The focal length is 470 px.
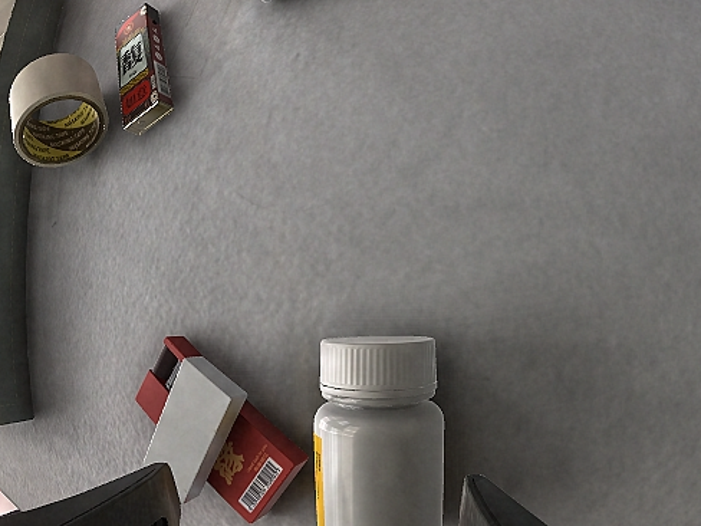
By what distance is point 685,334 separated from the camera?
11.2 centimetres

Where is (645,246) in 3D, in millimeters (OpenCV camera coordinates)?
(86, -4, 119)

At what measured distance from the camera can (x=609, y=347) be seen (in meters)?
0.121

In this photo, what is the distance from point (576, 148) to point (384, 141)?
0.207 feet

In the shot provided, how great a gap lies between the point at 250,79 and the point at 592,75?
0.129 metres

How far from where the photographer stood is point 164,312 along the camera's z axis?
0.184 m

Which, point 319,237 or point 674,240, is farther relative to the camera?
point 319,237

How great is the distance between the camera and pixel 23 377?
0.718ft

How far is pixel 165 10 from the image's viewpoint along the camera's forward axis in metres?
0.205

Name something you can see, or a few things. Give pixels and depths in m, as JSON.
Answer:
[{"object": "flat red box", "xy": [256, 449], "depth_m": 0.150}, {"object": "white block", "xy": [198, 446], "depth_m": 0.146}, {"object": "red patterned box", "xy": [142, 104], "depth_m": 0.186}, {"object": "white bottle", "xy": [362, 512], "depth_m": 0.108}, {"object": "white tape roll", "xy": [86, 128], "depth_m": 0.211}]

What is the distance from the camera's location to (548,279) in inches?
5.11

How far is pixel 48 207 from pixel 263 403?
0.569 ft

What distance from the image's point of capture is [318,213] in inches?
6.31

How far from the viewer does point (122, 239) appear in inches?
7.79

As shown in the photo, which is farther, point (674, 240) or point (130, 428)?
point (130, 428)

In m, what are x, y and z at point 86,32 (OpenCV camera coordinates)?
(-0.164, -0.139, 0.234)

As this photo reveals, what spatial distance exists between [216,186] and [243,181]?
0.013m

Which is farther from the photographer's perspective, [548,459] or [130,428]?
[130,428]
